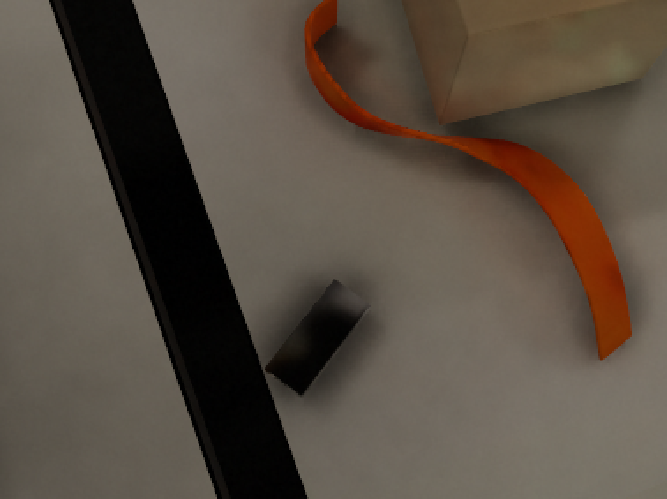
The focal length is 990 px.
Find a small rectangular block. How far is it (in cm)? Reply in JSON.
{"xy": [337, 305], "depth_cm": 28.0}
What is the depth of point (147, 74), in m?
1.092
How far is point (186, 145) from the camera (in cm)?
29.8
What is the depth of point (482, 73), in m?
0.276
